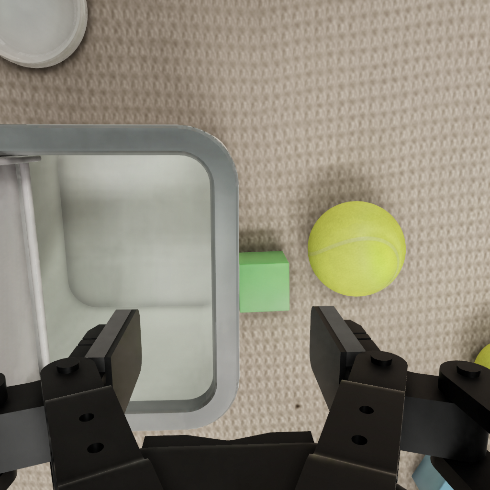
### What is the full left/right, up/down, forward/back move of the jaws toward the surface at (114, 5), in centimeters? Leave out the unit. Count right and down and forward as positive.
-7.4, -15.4, 20.4

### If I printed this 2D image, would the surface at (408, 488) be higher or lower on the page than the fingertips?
lower

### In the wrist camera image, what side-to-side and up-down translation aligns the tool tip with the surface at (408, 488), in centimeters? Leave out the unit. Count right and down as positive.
16.4, 24.1

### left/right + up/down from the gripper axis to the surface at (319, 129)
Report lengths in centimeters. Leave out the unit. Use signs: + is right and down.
7.1, -7.2

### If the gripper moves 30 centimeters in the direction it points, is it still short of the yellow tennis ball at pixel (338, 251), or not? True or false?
false

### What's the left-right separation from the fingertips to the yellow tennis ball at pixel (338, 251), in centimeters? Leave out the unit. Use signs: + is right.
7.4

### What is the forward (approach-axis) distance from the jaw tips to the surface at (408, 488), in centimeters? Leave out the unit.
20.4

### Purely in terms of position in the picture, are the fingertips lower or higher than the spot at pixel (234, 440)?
higher

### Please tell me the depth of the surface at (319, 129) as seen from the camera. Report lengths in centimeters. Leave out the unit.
33.7

